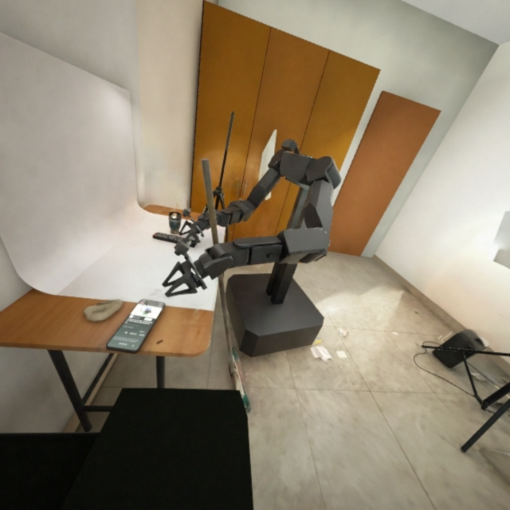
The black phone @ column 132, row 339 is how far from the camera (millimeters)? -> The depth is 468 mm.
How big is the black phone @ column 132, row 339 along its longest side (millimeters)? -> Somewhere around 161 mm.
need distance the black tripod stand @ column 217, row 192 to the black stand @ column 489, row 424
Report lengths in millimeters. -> It's about 2068 mm.
